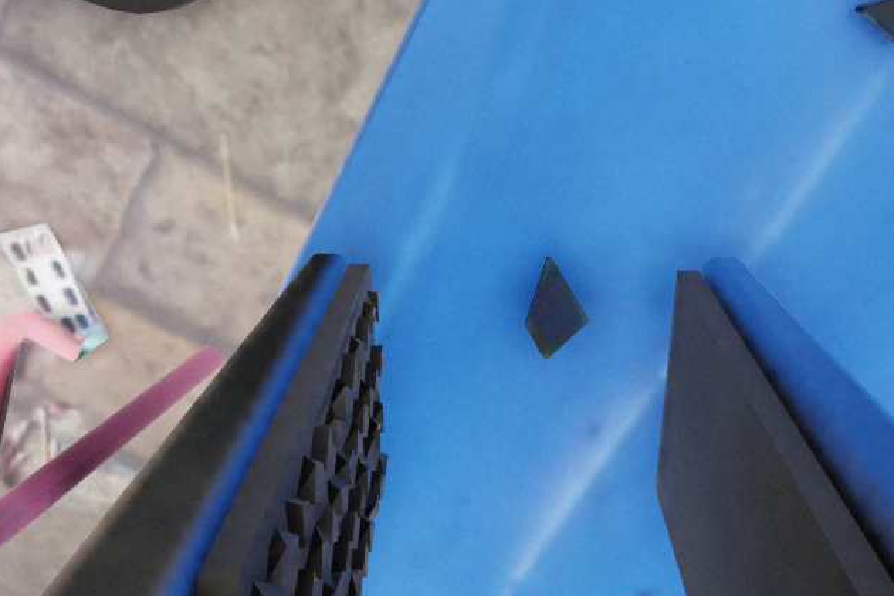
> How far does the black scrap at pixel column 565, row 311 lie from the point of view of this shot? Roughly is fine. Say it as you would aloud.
four inches
